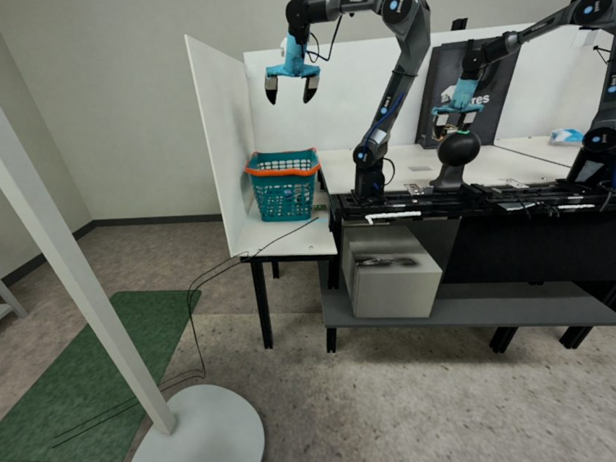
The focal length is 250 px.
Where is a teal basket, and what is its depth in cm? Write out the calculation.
Position in the image: (303, 177)
Opposite edges: (252, 188), (314, 183)
Apparent span = √((314 − 252)² + (188 − 183)²) = 62 px
Physical span ≈ 21.6 cm
Depth = focal length × physical span / apparent span = 250 × 21.6 / 62 = 87.1 cm
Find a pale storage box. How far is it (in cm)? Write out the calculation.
Position in the image: (404, 288)
Opposite edges: (343, 272), (441, 271)
Apparent span = √((441 − 343)² + (272 − 271)²) = 98 px
Physical span ≈ 32.9 cm
Depth = focal length × physical span / apparent span = 250 × 32.9 / 98 = 83.9 cm
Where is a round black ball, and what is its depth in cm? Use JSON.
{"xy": [454, 149], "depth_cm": 65.1}
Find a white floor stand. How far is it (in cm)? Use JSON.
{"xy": [224, 430], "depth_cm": 89.1}
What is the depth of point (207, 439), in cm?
87.1
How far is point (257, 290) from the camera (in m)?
1.03
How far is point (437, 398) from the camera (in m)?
0.97
